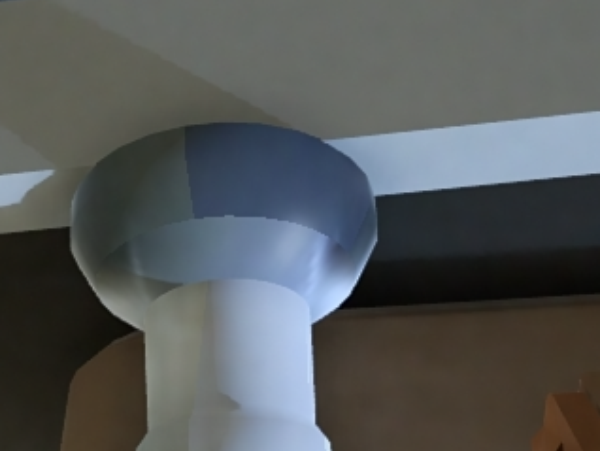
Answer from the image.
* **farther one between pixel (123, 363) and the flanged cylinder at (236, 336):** pixel (123, 363)
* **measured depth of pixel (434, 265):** 13.2 cm
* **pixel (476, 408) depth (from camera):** 12.5 cm
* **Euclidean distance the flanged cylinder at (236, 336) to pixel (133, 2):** 4.2 cm
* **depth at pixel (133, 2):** 11.9 cm
